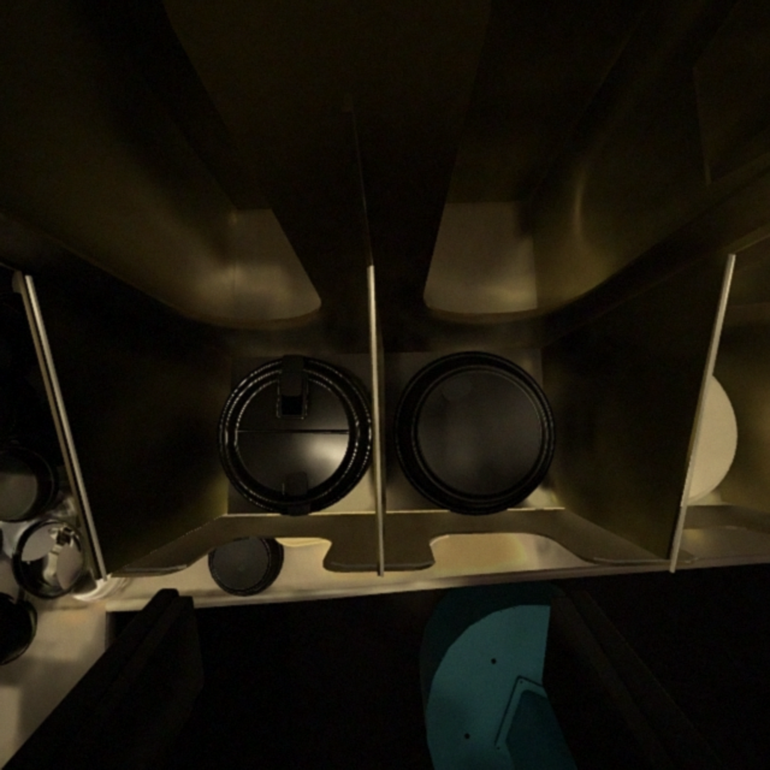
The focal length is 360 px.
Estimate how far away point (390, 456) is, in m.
0.225
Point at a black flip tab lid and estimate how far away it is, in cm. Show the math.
Pixel: (289, 395)
Opposite edges: (294, 355), (294, 506)
Span in the image = 506 − 355 = 151 px
Actual span ≈ 8.2 cm
Distance = focal length × actual span ÷ span in the image = 360 × 8.2 ÷ 151 = 19.5 cm
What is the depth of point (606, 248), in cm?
15.7
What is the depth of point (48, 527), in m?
0.426
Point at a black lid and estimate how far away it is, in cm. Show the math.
Pixel: (449, 452)
Opposite edges: (473, 351), (473, 516)
Span in the image = 516 − 351 = 165 px
Actual span ≈ 8.9 cm
Distance = focal length × actual span ÷ span in the image = 360 × 8.9 ÷ 165 = 19.4 cm
